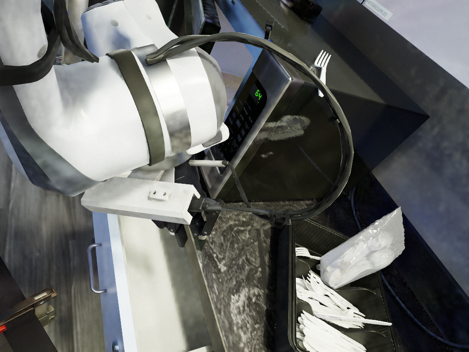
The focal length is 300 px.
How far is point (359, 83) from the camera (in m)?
0.642
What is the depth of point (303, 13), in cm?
80.2
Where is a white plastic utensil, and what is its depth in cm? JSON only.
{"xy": [360, 320], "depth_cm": 58.0}
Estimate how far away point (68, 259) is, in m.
1.303
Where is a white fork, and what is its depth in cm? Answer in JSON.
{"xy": [322, 79], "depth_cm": 52.5}
